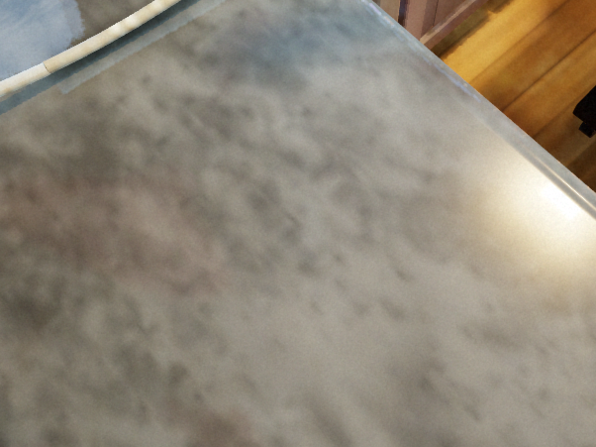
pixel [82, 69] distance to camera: 571mm
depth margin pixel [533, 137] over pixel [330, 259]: 1012mm
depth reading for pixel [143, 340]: 501mm
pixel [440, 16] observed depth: 1357mm
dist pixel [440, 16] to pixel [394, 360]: 991mm
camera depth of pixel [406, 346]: 491mm
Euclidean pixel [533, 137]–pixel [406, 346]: 1129mm
